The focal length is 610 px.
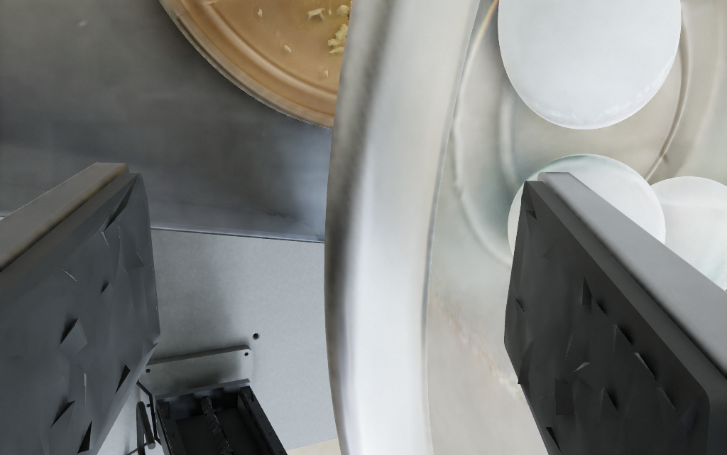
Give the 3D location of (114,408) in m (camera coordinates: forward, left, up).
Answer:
(0.067, 0.027, -0.020)

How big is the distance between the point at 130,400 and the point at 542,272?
956mm

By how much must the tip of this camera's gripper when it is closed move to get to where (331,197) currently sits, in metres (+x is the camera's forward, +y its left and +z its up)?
(-0.021, -0.001, 0.007)

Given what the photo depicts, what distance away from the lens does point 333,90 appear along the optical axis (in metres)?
0.344

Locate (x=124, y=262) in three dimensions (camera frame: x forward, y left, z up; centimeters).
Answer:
(7.0, 2.7, -0.4)

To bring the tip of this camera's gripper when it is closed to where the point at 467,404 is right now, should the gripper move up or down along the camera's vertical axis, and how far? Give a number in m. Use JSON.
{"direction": "down", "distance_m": 0.045}

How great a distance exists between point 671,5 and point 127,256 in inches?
5.15

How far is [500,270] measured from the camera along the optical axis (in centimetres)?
20.5

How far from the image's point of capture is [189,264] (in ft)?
2.898

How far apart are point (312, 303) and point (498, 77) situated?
853 mm

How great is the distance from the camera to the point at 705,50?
21.9cm

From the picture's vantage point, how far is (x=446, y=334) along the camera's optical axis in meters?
0.176

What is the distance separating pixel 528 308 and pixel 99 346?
4.7cm

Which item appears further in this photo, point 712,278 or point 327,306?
point 712,278

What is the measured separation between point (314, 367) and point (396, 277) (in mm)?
1021

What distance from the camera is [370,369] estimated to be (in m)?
0.065

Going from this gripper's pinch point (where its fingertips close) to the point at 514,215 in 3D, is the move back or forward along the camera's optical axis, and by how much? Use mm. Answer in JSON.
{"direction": "forward", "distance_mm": 97}

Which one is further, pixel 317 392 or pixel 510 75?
pixel 317 392

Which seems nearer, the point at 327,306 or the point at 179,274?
the point at 327,306

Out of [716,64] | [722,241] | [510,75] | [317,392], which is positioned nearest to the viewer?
[510,75]

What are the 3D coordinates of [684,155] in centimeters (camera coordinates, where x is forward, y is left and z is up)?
(23.5, -12.4, 2.8)

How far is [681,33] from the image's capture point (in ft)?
0.677

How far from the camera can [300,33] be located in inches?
12.87

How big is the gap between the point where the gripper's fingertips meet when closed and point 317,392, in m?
1.036

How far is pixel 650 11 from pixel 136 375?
129 mm

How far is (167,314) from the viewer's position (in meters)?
0.893

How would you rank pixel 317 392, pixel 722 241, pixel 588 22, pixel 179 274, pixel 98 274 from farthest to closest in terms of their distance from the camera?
pixel 317 392, pixel 179 274, pixel 722 241, pixel 588 22, pixel 98 274
